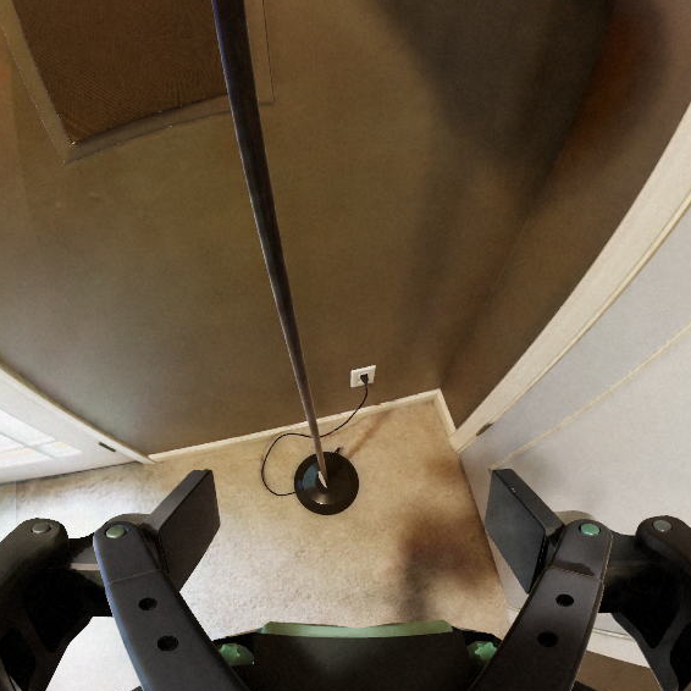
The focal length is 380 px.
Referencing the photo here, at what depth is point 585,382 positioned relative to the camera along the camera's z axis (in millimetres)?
583

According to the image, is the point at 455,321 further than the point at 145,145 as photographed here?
Yes

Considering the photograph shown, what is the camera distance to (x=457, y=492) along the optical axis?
122.9 cm

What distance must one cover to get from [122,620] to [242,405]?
3.441ft

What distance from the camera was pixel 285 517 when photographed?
3.908 ft

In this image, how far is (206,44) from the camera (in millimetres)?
275

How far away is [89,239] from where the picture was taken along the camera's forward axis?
0.432 metres

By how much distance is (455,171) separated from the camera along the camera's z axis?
0.512 metres

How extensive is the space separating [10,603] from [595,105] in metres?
0.678

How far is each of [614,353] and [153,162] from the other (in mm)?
705

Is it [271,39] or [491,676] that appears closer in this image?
[491,676]

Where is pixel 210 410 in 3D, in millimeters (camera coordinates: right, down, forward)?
(-382, 184, 1018)

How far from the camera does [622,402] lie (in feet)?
1.668

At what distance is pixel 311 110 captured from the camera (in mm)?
382

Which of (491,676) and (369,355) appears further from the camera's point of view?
(369,355)

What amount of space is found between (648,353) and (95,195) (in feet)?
2.552

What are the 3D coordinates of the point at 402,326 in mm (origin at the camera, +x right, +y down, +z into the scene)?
(134, -45, 886)

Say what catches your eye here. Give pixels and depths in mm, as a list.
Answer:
- floor lamp (324, 473): 1039 mm
